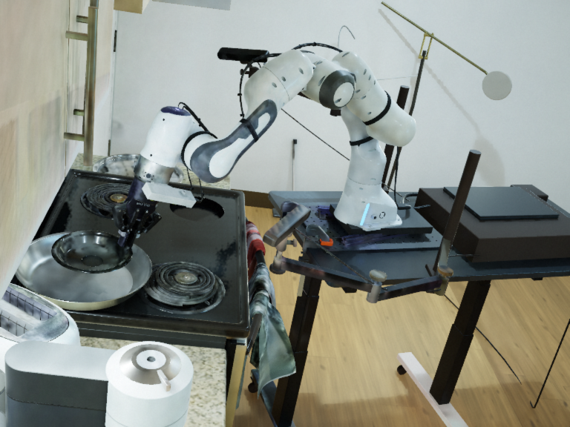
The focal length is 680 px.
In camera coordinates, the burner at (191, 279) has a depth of six feet.
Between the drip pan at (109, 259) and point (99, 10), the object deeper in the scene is the drip pan at (109, 259).
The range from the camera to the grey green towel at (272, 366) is six feet.
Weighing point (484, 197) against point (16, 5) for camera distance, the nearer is point (16, 5).
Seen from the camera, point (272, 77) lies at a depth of five feet.
